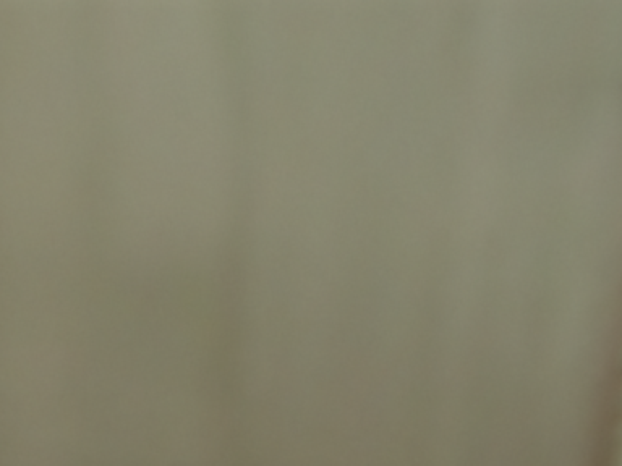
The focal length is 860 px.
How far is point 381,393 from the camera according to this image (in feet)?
0.219

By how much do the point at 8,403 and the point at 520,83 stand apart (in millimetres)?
45

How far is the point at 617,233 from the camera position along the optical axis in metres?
0.061

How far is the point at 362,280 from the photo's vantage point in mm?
63

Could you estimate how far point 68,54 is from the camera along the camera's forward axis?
0.056 metres

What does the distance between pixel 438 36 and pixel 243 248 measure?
0.020 m

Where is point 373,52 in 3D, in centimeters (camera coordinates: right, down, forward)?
(0.4, -1.2, 5.6)

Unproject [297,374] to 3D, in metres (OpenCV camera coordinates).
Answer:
(-0.001, 0.011, 0.066)

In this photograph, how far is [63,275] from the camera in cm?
6.3

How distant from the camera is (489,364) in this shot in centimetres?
6.6

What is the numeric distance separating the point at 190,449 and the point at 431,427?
19mm

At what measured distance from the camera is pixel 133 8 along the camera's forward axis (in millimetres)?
55

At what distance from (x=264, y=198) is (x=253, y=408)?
0.70 inches

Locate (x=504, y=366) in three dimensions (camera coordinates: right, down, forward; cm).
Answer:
(1.5, 1.0, 6.6)

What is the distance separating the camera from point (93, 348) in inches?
2.58

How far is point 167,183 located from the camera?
60 mm

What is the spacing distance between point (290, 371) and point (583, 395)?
23 mm
